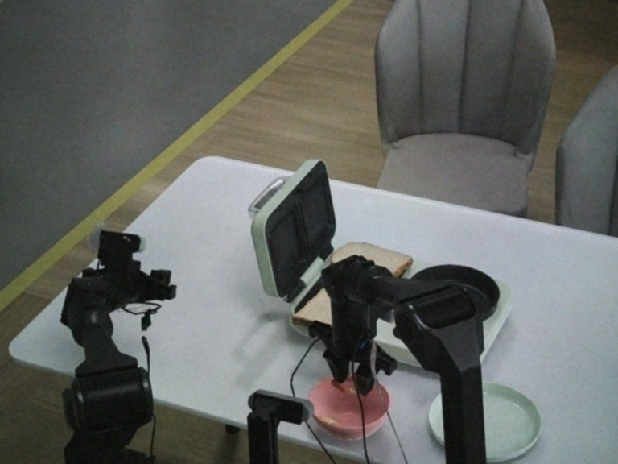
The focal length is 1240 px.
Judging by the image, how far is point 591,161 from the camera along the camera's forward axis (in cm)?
285.1

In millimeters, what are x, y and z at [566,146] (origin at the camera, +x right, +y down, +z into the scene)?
(582, -194, 2813)

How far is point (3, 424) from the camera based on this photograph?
3.148m

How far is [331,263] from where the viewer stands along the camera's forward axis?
89.55 inches

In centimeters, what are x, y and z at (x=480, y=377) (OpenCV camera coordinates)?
(21.5, 18.2, 155.7)

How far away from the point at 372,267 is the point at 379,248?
58.0cm

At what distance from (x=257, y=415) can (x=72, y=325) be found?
0.959 feet

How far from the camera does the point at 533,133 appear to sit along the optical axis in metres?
3.256

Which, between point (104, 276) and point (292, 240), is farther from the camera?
point (292, 240)

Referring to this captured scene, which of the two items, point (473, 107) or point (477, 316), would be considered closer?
point (477, 316)

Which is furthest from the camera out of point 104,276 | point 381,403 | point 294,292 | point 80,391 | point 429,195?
point 429,195

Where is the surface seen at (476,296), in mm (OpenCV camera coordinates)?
(300, 116, 2221)

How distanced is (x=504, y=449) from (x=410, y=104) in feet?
5.213

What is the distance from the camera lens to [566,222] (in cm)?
286.3

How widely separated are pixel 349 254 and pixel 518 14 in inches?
49.59

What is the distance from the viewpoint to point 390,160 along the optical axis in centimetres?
328.6

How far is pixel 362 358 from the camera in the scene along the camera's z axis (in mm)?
1886

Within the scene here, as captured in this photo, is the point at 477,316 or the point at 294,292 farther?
the point at 294,292

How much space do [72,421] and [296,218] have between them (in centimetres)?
58.8

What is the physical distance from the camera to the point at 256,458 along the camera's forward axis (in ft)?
5.454

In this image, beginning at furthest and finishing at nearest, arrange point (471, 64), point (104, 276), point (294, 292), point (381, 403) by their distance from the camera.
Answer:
point (471, 64)
point (294, 292)
point (381, 403)
point (104, 276)

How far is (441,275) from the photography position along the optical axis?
225.6cm

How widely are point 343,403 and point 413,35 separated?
1.538 meters
